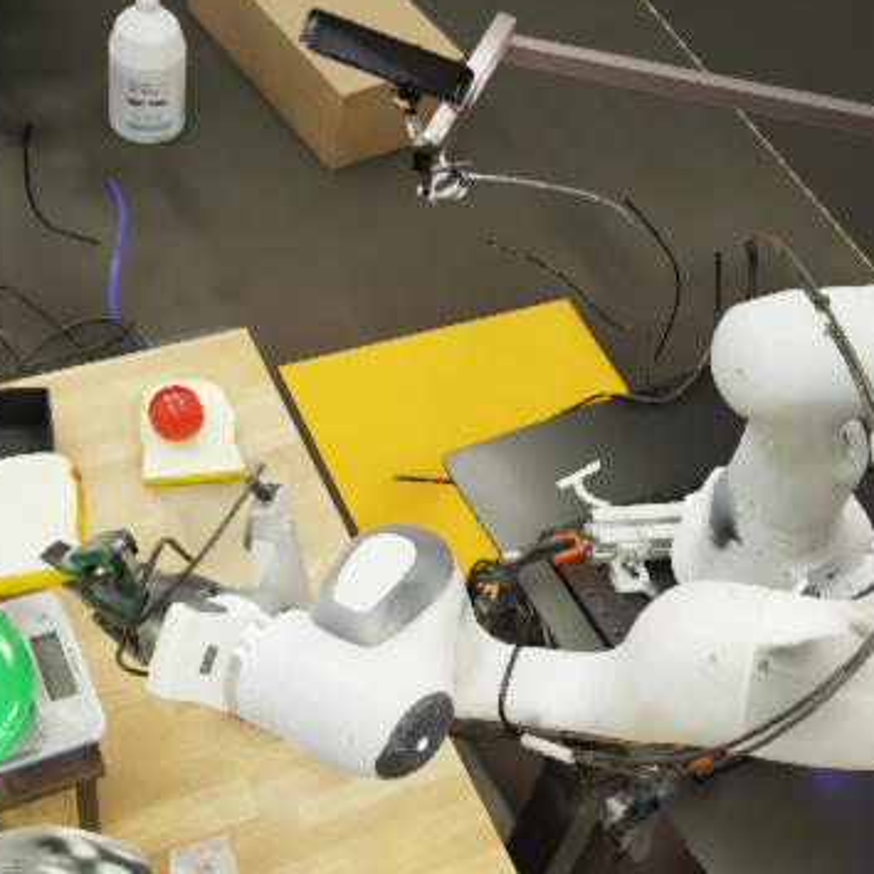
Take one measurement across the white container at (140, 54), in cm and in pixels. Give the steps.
Physical size ~ 14.4 cm
Edge pixels: (109, 54), (184, 54)
Apparent size = 184 - 109 = 75 px
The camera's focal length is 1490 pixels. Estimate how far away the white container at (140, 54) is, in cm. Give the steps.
Depth = focal length * physical size / apparent size = 1490 * 14.4 / 75 = 286.1 cm
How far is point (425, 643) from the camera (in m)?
1.020
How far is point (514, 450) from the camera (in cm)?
166.3
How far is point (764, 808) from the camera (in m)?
1.420
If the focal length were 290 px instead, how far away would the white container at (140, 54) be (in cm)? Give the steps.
Depth = focal length * physical size / apparent size = 290 * 14.4 / 75 = 55.7 cm
